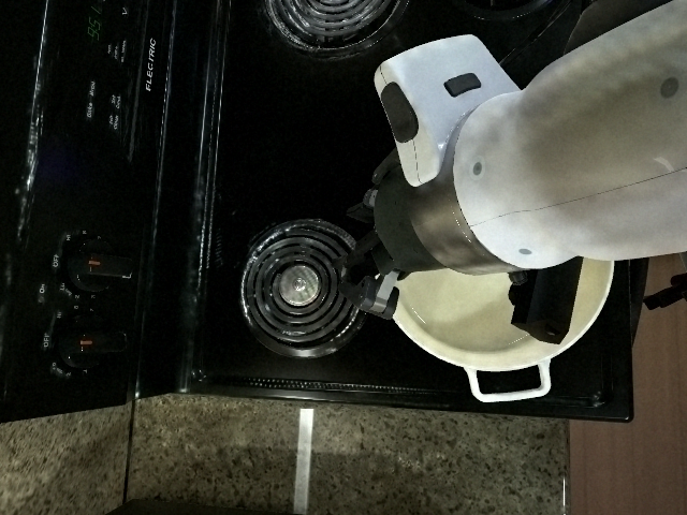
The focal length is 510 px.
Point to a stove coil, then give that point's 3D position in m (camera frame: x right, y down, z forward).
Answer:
[292,283], at (-0.067, 0.035, 0.679)

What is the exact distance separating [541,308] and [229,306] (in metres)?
0.485

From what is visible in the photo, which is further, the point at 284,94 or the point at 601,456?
the point at 601,456

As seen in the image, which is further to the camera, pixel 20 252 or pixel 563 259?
pixel 20 252

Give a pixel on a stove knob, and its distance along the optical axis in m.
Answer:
(88, 265), 0.466 m

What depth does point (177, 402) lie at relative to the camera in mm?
747

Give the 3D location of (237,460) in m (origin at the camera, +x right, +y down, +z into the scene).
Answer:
(-0.148, 0.285, 0.721)

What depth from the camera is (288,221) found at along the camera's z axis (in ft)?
2.316

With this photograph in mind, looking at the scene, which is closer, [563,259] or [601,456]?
[563,259]

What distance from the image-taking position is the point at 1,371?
1.396 feet

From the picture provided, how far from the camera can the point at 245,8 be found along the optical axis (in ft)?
2.515

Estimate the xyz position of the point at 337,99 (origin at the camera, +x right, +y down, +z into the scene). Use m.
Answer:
(-0.008, -0.222, 0.723)

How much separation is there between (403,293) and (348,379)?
5.23 inches

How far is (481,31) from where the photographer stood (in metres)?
0.704

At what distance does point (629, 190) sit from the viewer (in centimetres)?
16.5

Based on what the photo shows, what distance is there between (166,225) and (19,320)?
246 millimetres

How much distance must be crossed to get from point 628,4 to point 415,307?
47.1 centimetres

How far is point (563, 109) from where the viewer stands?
17.9 cm

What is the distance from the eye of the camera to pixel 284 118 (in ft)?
2.398
